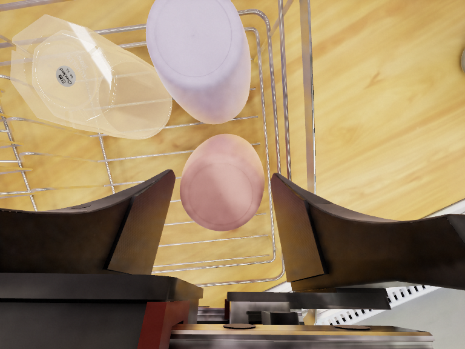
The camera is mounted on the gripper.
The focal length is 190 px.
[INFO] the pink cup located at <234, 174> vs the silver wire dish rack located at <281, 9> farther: the silver wire dish rack
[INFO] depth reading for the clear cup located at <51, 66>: 0.120 m
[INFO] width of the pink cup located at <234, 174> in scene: 0.054 m
